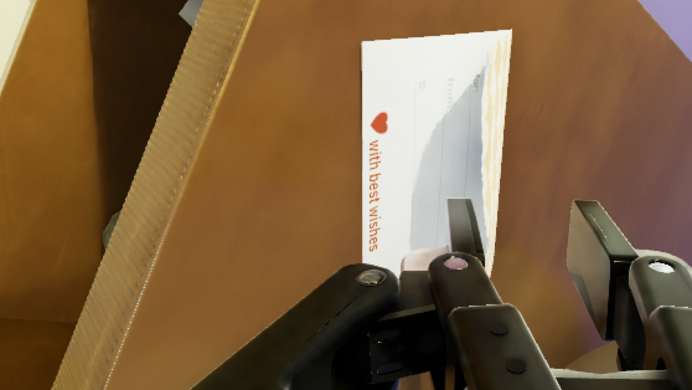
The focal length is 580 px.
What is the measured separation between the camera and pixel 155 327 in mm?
166

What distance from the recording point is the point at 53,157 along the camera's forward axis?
1.638 ft

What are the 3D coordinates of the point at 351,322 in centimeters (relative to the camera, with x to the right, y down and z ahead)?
(0.2, 2.3, 10.7)

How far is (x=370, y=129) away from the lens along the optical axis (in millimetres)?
184

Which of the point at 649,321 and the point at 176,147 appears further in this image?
the point at 176,147

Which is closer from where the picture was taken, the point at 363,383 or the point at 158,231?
the point at 363,383

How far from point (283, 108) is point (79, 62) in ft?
1.249

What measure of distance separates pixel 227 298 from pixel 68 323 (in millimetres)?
433

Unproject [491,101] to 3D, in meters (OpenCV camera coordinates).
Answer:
(0.046, -0.030, 0.179)

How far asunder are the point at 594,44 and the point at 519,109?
2.08 inches

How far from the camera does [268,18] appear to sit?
156 mm

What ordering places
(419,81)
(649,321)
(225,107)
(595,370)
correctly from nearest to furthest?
(649,321) → (225,107) → (419,81) → (595,370)

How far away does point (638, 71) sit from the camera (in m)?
0.267

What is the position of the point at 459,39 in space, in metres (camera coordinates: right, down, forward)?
(0.039, -0.053, 0.193)

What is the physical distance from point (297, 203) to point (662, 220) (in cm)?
25.6

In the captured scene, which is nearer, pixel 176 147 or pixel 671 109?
pixel 176 147

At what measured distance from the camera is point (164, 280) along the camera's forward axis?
6.43 inches

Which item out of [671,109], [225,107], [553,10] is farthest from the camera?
[671,109]

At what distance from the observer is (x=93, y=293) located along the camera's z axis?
185 mm

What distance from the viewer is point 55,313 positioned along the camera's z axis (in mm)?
541

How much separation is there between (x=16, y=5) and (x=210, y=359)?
505mm

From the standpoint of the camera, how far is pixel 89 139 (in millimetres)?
510
